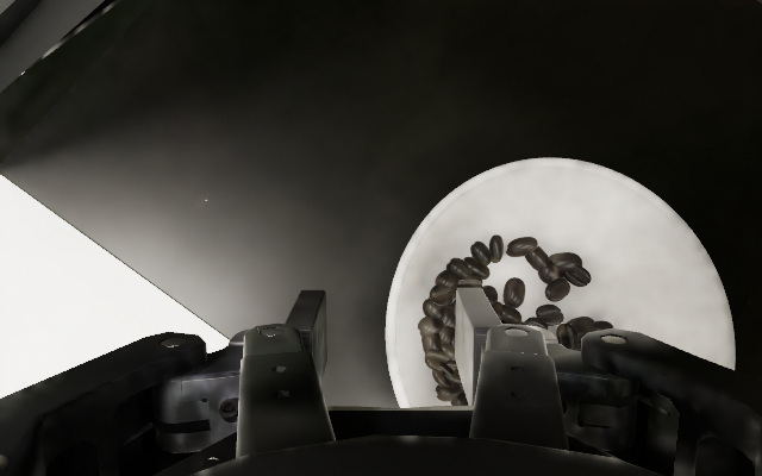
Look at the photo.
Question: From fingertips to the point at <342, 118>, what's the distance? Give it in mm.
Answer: Around 105 millimeters.

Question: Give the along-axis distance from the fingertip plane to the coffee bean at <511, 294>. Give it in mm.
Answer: Around 56 millimeters.

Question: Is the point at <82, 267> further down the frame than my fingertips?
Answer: No.

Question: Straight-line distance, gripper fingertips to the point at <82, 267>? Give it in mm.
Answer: Around 198 millimeters.

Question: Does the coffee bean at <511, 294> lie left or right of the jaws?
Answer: Right.

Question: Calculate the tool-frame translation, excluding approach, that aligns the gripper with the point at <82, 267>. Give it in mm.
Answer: Left 155 millimeters, down 11 millimeters.

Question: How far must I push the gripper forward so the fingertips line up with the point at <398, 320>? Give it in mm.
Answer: Around 30 millimeters.

